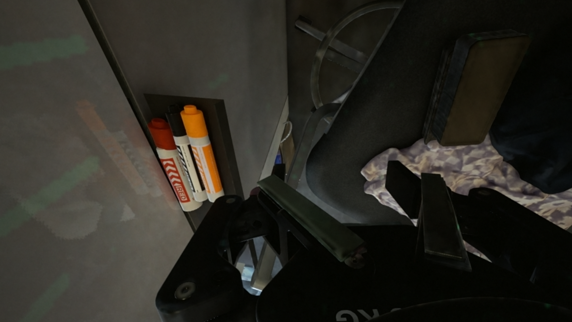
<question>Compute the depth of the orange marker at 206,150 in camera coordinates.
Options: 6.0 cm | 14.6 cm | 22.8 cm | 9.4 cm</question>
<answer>22.8 cm</answer>
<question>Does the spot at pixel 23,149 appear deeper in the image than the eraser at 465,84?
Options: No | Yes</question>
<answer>No</answer>
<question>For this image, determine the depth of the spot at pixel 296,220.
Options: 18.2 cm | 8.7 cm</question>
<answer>8.7 cm</answer>
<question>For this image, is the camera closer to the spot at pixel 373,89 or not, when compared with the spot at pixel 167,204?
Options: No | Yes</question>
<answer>No</answer>
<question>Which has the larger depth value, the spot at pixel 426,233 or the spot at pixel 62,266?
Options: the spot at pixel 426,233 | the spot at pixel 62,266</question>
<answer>the spot at pixel 62,266</answer>
